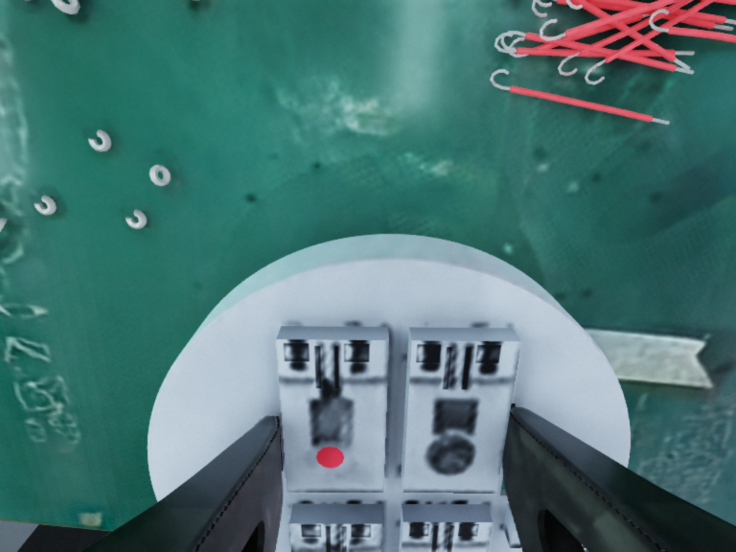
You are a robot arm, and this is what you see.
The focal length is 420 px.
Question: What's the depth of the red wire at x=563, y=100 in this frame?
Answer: 11.1 centimetres

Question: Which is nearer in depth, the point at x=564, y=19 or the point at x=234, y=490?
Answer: the point at x=234, y=490

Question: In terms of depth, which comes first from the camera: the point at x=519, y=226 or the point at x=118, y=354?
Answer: the point at x=519, y=226

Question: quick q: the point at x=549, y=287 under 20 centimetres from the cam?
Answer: yes

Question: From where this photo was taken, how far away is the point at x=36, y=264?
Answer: 13.9 centimetres

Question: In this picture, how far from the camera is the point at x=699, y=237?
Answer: 12.6 centimetres

